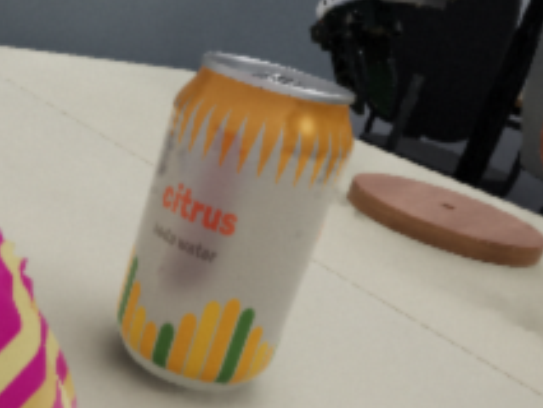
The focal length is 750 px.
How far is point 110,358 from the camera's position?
11.05 inches

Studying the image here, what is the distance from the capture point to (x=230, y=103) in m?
0.250

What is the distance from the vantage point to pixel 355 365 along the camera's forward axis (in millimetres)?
350

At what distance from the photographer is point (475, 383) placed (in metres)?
0.375

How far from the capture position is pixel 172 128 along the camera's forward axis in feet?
0.868

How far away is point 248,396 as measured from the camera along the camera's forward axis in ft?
0.955

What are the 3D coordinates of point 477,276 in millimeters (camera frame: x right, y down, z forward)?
(127, 49, 543)

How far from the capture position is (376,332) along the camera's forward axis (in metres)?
0.394

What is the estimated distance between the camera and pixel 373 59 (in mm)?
776

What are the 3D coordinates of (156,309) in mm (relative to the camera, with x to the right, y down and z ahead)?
(-42, 38, 268)

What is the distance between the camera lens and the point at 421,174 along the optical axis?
0.834 meters

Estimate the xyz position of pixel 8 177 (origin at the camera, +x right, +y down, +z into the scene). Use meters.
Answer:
(-0.158, -0.017, 0.434)
